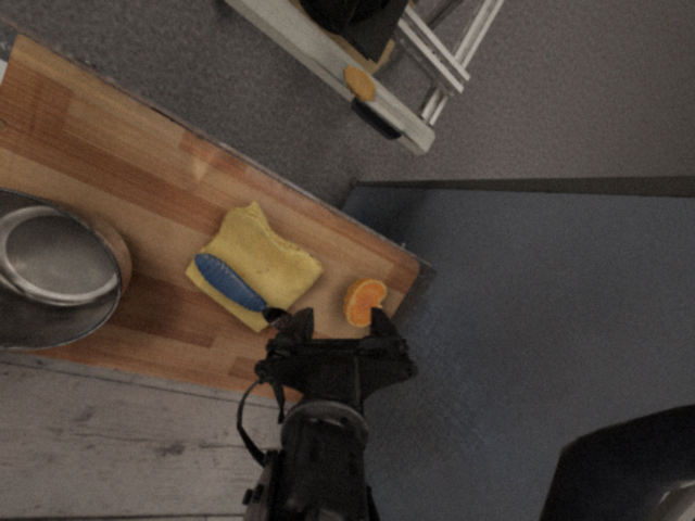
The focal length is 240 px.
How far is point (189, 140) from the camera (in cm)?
20.5
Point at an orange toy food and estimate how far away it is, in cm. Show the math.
Pixel: (369, 295)
Opposite edges: (354, 326), (372, 278)
Span in pixels = sqrt((372 - 354)^2 + (326 - 278)^2) = 51 px
Real span ≈ 6.1 cm
Depth = focal length * real span / span in pixels = 240 * 6.1 / 51 = 28.7 cm
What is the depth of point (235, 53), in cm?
65.4
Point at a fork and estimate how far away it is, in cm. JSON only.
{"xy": [226, 275], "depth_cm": 22.2}
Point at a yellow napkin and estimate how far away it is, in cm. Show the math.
Pixel: (273, 257)
Opposite edges: (221, 223), (308, 287)
Span in pixels = sqrt((308 - 221)^2 + (287 - 223)^2) = 108 px
Real span ≈ 10.7 cm
Depth = focal length * real span / span in pixels = 240 * 10.7 / 108 = 23.8 cm
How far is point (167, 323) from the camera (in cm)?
24.5
